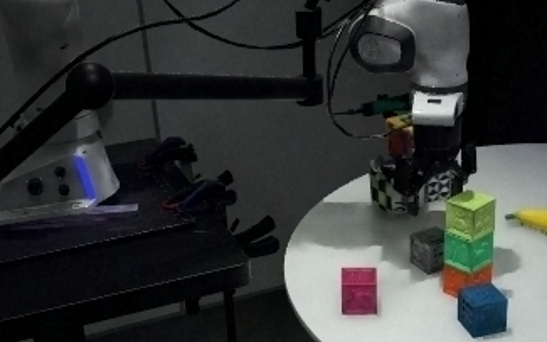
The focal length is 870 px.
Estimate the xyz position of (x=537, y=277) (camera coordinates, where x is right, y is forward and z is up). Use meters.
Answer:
(0.423, 1.363, -0.169)

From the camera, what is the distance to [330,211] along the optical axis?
1637mm

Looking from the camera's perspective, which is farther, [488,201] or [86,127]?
[86,127]

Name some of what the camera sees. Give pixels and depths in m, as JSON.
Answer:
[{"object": "magenta block", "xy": [354, 290], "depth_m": 1.285}, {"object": "dark blue block", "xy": [478, 307], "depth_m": 1.204}, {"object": "light green block", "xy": [478, 219], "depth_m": 1.260}]

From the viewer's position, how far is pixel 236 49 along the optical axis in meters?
2.48

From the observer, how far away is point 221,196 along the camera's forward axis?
1408mm

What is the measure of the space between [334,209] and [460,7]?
1.754 ft

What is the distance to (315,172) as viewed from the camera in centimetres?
271.1

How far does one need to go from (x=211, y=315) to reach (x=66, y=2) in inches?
63.12

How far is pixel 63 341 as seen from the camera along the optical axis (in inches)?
47.81

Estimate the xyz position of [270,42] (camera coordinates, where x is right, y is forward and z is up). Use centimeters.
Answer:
(-0.8, 251.1, 36.3)

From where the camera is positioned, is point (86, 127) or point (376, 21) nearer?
point (376, 21)

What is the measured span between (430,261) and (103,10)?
50.58 inches

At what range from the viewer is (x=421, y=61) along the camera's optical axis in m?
1.26

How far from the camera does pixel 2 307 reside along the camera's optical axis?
1191 mm

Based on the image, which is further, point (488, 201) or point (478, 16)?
point (478, 16)

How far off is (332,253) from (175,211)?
0.910 ft

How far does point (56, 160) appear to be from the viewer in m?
1.37
